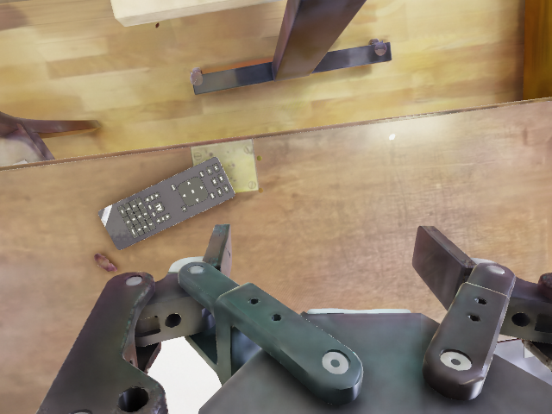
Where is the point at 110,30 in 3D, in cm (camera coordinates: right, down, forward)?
(-54.0, -57.7, 113.3)

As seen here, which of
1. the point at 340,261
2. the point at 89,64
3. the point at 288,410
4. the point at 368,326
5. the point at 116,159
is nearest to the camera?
the point at 288,410

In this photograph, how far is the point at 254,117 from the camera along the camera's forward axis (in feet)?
3.97

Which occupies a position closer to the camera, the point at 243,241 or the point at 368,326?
the point at 368,326

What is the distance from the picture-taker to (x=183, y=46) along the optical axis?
45.50 inches

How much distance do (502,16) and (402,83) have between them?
414mm

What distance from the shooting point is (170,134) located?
1.20 m

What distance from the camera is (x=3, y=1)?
1097mm

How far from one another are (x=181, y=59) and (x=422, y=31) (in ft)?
2.74

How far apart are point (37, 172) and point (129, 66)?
856 millimetres

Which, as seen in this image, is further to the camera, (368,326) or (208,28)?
(208,28)

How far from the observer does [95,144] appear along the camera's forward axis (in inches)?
46.76

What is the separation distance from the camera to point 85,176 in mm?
440

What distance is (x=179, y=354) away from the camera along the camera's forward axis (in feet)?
1.55

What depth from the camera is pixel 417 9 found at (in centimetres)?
118.9

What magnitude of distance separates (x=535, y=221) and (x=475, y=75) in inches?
38.16

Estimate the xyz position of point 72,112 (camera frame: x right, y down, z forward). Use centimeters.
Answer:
(-68.4, -31.8, 116.6)

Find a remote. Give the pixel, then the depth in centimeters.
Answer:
(149, 205), 42.1 centimeters
